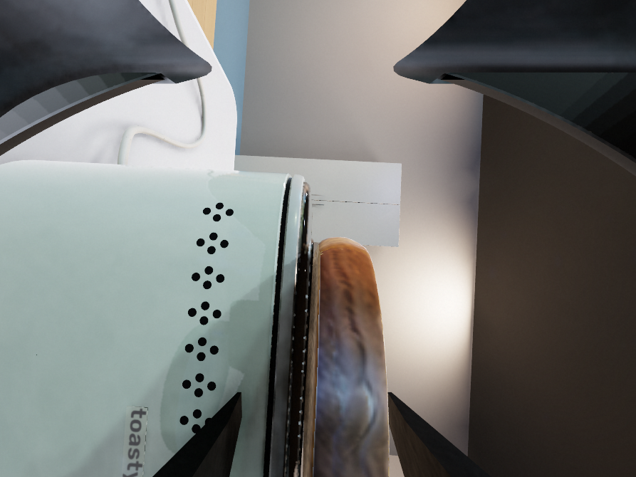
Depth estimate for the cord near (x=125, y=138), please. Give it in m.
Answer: Approximately 0.181 m
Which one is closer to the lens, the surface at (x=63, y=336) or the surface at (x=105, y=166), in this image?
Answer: The surface at (x=63, y=336)
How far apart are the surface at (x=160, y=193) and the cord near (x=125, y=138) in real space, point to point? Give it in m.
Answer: Approximately 0.140 m
